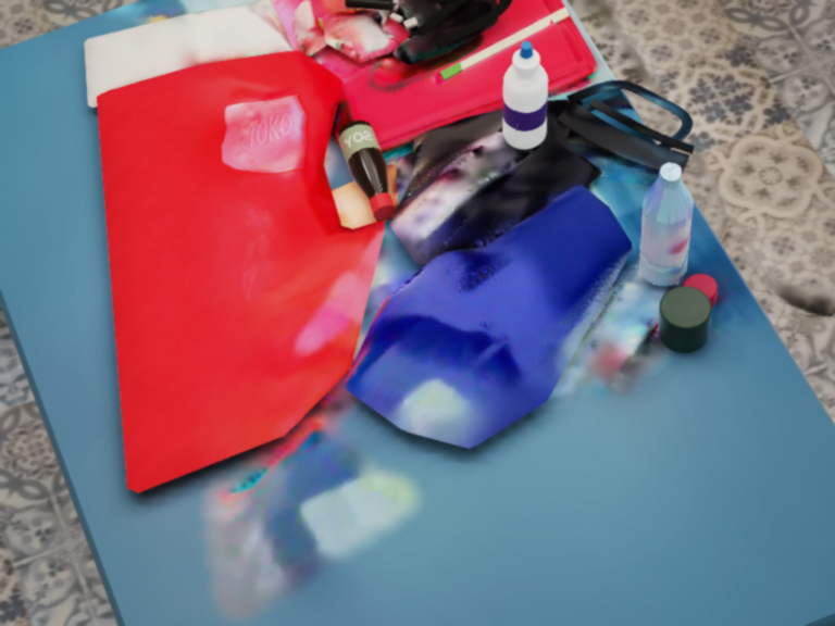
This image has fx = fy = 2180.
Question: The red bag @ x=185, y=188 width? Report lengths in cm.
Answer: 36

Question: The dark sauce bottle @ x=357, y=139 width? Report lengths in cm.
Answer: 5

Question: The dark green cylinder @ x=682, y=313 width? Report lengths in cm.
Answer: 7

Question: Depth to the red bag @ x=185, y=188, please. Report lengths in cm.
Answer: 295

